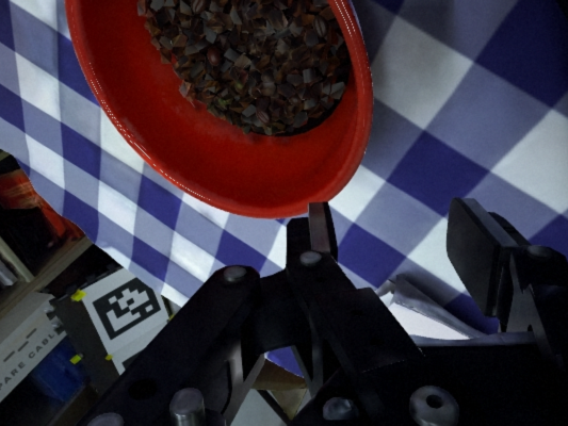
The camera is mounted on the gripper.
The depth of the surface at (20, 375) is 136.9 cm.
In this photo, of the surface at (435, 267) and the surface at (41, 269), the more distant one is the surface at (41, 269).
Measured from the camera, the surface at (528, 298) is 10.2 cm away.
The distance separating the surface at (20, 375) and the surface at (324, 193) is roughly 141.3 cm.
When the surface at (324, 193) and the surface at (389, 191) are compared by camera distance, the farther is the surface at (389, 191).
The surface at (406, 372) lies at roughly 7.6 cm from the camera.
